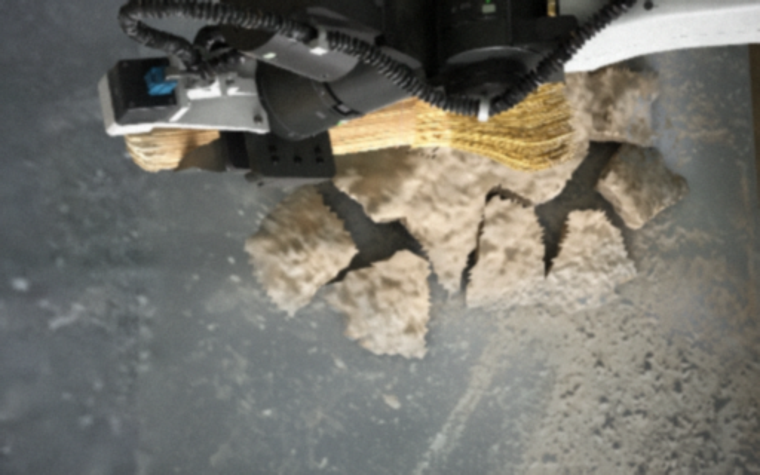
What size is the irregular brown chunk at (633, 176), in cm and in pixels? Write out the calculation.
True span ≈ 5.1 cm
Edges: (614, 154), (661, 209)
Span in the image = √((661 - 614)² + (209 - 154)²) = 72 px
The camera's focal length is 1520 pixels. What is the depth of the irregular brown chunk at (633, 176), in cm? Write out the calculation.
Distance from the camera = focal length · true span / span in the image = 1520 · 5.1 / 72 = 107.7 cm
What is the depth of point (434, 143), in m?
0.979
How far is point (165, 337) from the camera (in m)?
1.027
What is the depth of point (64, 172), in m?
1.036
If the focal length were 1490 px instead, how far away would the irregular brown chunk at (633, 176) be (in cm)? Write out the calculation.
Distance from the camera = focal length · true span / span in the image = 1490 · 5.1 / 72 = 105.5 cm
